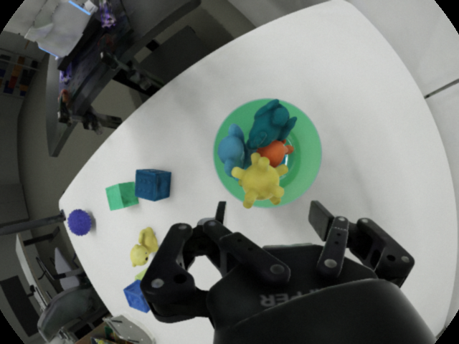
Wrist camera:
Is the separation between the green cube at 118,198 and the tool tip below 65 cm?
yes
lateral/vertical alignment correction for the dark teal toy at 273,118
right: 1.6 cm, then up: 8.3 cm
How much left-right adjustment before the fingers are lined up with the dark blue cube at 154,186?
left: 18.1 cm
